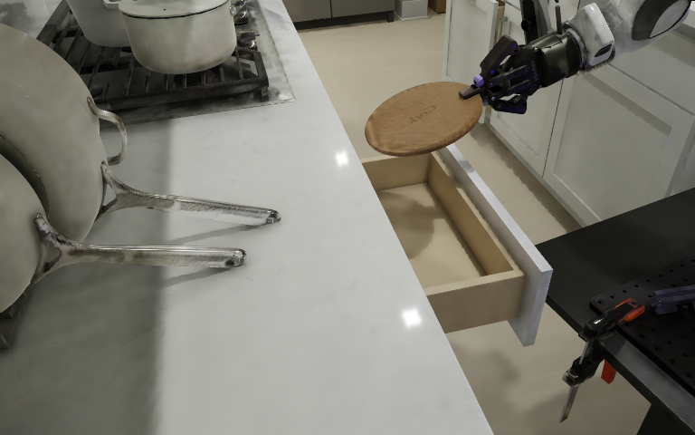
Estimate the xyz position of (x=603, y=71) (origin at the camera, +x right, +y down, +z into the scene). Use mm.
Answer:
(813, -465, 1724)

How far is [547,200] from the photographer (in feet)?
7.553

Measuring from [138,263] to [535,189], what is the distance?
6.768ft

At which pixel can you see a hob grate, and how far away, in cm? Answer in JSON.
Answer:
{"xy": [179, 98], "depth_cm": 97.0}

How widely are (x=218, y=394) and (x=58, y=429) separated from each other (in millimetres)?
145

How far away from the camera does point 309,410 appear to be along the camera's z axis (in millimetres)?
499

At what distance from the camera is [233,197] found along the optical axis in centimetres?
77.7

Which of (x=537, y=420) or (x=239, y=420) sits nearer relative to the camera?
(x=239, y=420)

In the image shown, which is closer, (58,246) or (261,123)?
(58,246)

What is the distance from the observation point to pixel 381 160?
1051 mm

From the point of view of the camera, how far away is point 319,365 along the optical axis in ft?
1.766

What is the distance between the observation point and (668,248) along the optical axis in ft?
3.079

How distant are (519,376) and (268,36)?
119.1cm

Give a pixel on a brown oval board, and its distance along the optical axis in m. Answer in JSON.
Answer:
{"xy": [430, 106], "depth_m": 0.854}

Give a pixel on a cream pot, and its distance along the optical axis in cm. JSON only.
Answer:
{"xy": [217, 33], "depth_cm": 99.1}

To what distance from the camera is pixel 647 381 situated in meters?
0.726

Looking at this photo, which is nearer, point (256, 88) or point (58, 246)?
point (58, 246)

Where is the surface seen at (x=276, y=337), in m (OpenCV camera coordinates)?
(-0.075, 0.126, 0.569)

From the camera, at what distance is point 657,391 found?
71.5cm

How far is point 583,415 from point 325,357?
1.247 m

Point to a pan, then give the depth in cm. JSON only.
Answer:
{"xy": [23, 236], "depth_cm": 51.9}
